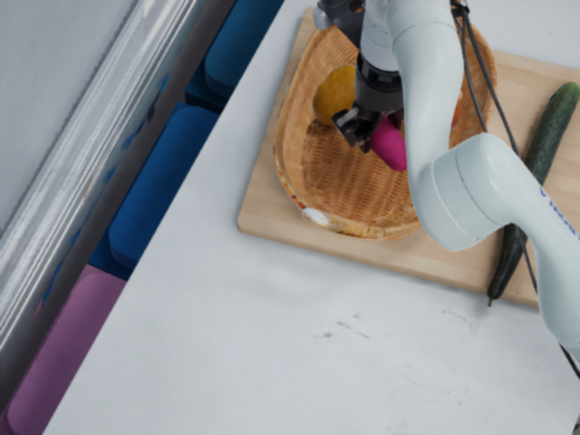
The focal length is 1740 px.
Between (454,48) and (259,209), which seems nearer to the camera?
(454,48)

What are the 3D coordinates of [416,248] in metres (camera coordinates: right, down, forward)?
(0.164, 0.041, 2.251)

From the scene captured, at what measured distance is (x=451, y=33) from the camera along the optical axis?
180.4 cm

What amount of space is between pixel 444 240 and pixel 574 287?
145 mm

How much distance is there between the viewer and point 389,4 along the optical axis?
1.840 metres

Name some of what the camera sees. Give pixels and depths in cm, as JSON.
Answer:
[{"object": "dark green cucumber", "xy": [547, 129], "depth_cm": 229.3}]

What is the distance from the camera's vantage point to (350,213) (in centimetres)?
226.7

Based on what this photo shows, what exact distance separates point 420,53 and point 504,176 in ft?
0.617

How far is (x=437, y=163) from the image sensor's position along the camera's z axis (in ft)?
5.580

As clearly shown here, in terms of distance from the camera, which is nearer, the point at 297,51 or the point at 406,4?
the point at 406,4

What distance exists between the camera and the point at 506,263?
221.3cm

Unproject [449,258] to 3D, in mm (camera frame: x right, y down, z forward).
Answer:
(206, 53, 2246)

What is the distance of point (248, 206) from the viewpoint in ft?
7.469

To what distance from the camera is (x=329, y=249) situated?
2.252m

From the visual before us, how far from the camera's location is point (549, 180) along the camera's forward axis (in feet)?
7.542

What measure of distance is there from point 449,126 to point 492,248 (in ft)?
1.629

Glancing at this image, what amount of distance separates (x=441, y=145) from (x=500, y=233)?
521mm

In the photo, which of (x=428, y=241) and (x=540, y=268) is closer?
(x=540, y=268)
